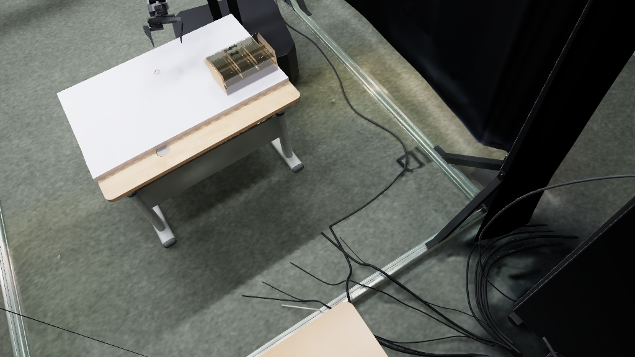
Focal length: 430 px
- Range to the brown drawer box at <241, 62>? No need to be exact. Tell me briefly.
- The camera sees the brown drawer box at <241, 62> at a depth of 1.6m.
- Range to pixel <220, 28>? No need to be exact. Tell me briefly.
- The camera sees pixel <220, 28> at a depth of 1.9m.
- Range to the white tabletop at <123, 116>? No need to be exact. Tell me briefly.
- The camera sees the white tabletop at <123, 116> at a depth of 1.7m.
